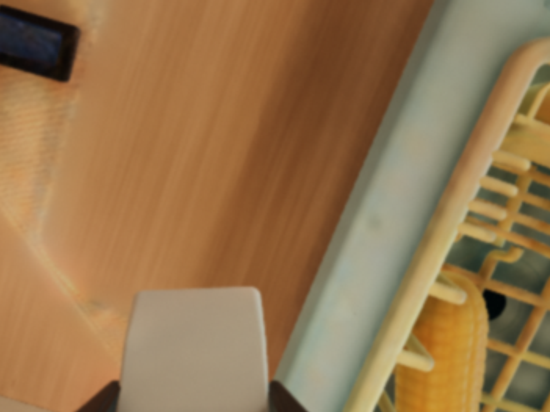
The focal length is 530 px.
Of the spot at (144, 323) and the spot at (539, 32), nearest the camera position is the spot at (144, 323).
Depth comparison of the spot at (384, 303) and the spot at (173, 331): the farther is the spot at (384, 303).
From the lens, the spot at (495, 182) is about 16.9 centimeters away.
